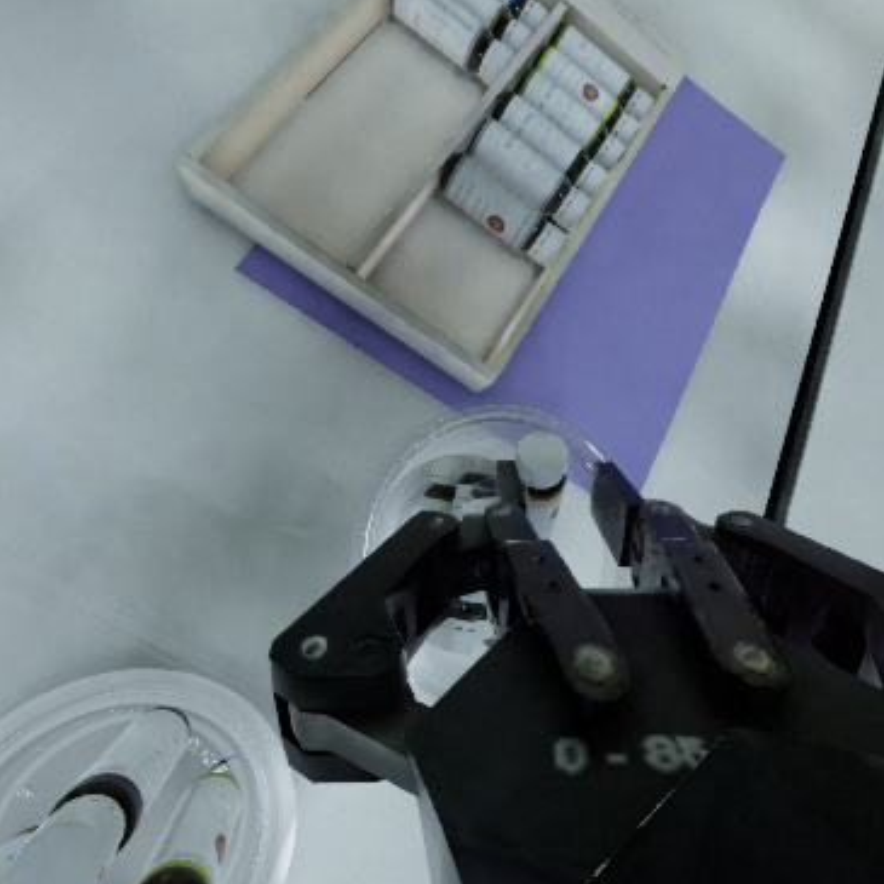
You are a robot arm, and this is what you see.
> vertical distance from gripper axis to the light wooden tray at column 359, row 129 (end-effector frame), in cm? Roughly is fine. Write numbers in words.
Up by fifteen centimetres
> Would the surface at column 180, row 64 remain out ahead of the end effector after it moves 7 centimetres forward?
Yes
> Lateral offset, tool tip to the light wooden tray at column 359, row 129, in cm? Roughly is fine. Write numbers in words.
Left by nine centimetres
> Which way, and how far, should the hand shift sideways to be centered on the surface at column 180, row 64, in cm? Roughly is fine. Write numbers in words.
Left by nineteen centimetres
> Camera-to-light wooden tray at column 359, row 129 range, in cm? Roughly is fine. Write numbers in words.
Twenty-seven centimetres
